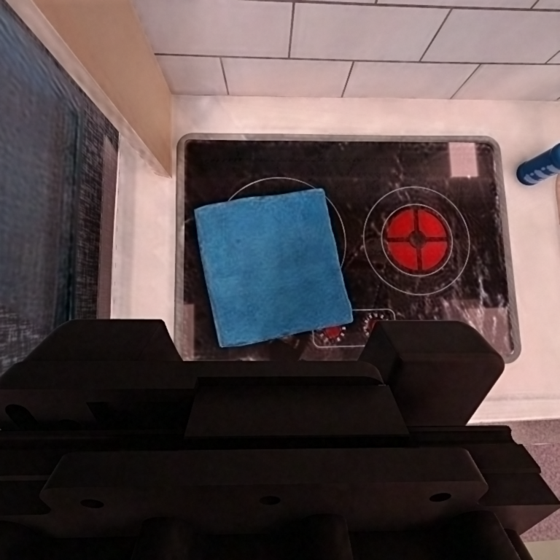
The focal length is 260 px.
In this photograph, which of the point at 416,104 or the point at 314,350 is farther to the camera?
the point at 416,104

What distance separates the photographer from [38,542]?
0.112 ft

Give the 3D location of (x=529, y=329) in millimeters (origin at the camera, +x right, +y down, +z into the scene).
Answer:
(209, 41, 222)

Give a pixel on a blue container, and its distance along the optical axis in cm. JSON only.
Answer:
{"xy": [539, 165], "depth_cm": 21.3}

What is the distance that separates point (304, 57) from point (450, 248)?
0.186m

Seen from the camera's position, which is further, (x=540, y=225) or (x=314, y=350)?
(x=540, y=225)

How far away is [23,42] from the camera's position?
22.4cm

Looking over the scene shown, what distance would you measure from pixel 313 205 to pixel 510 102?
0.695 ft

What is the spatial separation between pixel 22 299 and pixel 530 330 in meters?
0.423

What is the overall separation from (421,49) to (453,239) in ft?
0.466

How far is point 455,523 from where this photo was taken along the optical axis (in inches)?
1.35

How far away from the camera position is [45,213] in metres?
0.243

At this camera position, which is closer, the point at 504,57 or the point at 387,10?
the point at 387,10

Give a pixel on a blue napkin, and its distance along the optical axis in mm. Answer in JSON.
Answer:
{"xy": [250, 295], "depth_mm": 200}

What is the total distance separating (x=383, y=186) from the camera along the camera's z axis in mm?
222

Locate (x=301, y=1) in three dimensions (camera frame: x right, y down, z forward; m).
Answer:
(0.013, -0.165, 0.157)

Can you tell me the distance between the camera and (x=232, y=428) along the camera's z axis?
0.034m

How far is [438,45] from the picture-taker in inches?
7.36

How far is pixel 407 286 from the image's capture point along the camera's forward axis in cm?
21.6
